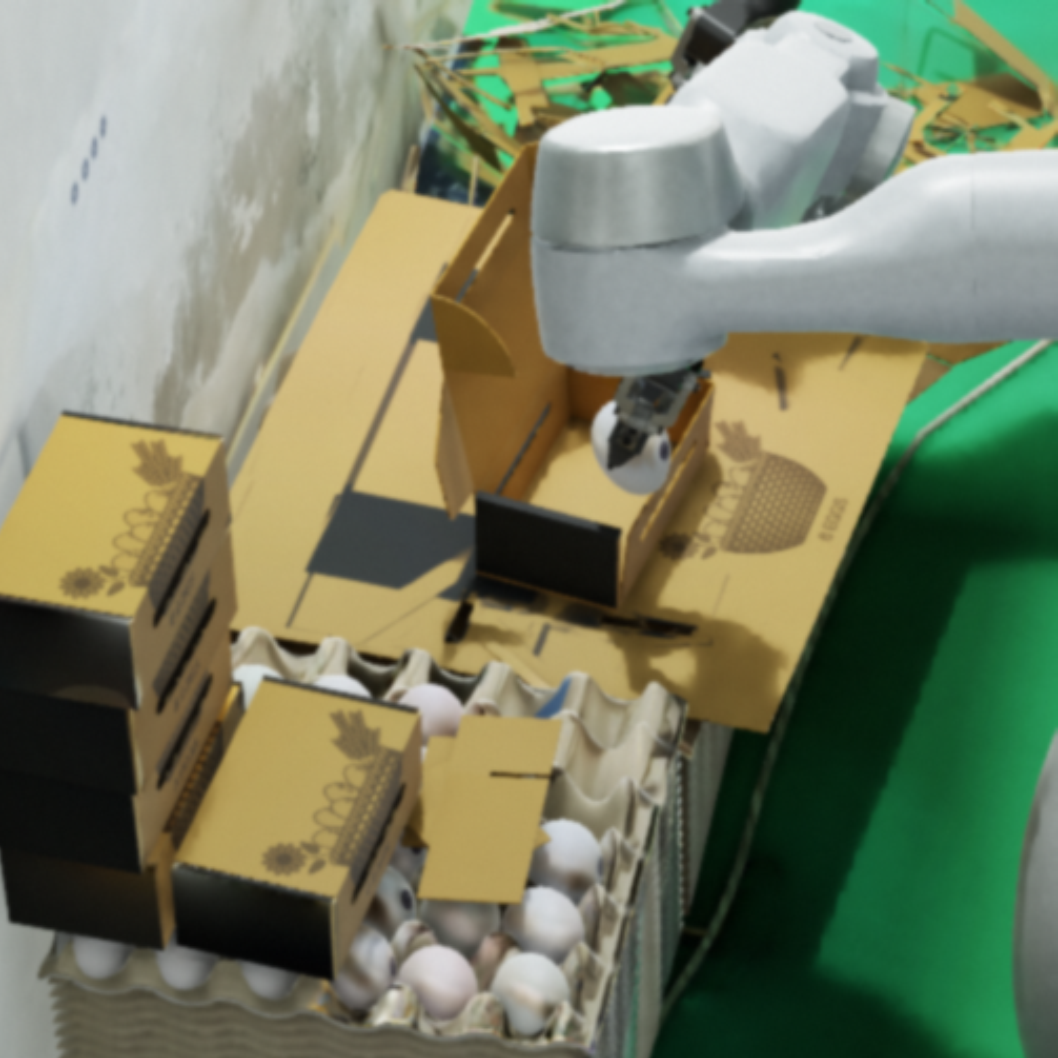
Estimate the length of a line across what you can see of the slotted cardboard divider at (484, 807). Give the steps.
Real size ≈ 5.7 cm
Edges: (442, 797), (540, 820)
Size in pixels = √((540 - 442)² + (820 - 797)²) = 101 px
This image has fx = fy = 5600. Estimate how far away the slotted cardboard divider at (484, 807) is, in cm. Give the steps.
Distance = focal length × real size / size in pixels = 5600 × 5.7 / 101 = 316.0 cm
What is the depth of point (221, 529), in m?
2.959
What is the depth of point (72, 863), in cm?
298.0
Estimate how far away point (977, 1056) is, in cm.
320.4
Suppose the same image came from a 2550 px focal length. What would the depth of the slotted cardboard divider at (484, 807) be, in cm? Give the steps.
Distance = focal length × real size / size in pixels = 2550 × 5.7 / 101 = 143.9 cm
